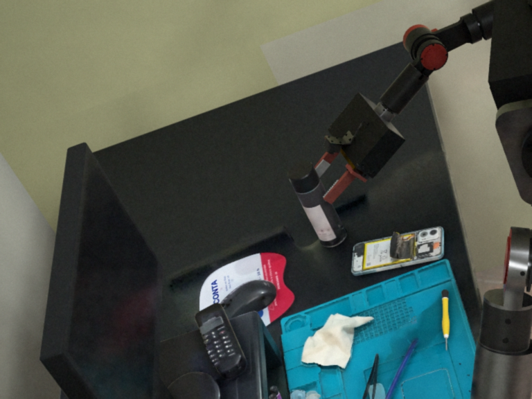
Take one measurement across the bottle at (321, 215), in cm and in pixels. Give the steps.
Actual span ≈ 4.8 cm
Edges: (310, 221), (334, 209)
Apparent span = sqrt((334 - 310)^2 + (221 - 209)^2) = 27 px
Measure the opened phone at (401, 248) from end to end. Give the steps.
Actual span ≈ 16.4 cm
Edges: (352, 258), (443, 240)
Apparent span = sqrt((443 - 352)^2 + (258 - 240)^2) = 93 px
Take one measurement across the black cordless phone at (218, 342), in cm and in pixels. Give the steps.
Actual span ≈ 5.1 cm
Edges: (205, 348), (235, 335)
Apparent span = sqrt((235 - 205)^2 + (348 - 335)^2) = 33 px
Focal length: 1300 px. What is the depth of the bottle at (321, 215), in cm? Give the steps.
Depth = focal length * actual span / apparent span = 1300 * 4.8 / 27 = 231.1 cm
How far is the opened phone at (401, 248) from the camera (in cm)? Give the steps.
Depth = focal length * actual span / apparent span = 1300 * 16.4 / 93 = 229.2 cm
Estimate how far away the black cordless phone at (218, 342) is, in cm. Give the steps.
Depth = focal length * actual span / apparent span = 1300 * 5.1 / 33 = 200.9 cm
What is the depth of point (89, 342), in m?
1.71
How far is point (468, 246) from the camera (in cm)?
220.4
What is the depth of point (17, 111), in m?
2.81
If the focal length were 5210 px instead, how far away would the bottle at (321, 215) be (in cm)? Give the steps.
Depth = focal length * actual span / apparent span = 5210 * 4.8 / 27 = 926.2 cm
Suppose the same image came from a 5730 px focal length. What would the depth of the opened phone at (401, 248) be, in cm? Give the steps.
Depth = focal length * actual span / apparent span = 5730 * 16.4 / 93 = 1010.5 cm
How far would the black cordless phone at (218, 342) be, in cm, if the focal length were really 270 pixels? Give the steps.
Depth = focal length * actual span / apparent span = 270 * 5.1 / 33 = 41.7 cm
